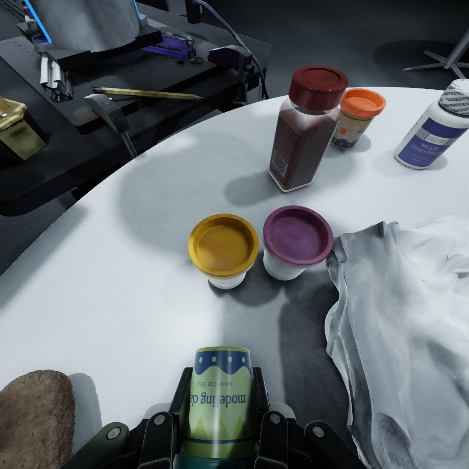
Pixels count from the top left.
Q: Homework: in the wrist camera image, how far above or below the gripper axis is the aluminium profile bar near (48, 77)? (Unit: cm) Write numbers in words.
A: thirty-two centimetres up
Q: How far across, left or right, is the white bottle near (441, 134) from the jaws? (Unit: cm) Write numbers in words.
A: twenty-three centimetres right
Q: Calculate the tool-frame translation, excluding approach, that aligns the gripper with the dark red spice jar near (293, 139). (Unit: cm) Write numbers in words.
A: six centimetres right / nineteen centimetres up
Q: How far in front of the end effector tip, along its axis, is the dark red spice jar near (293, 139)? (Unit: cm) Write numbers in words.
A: four centimetres
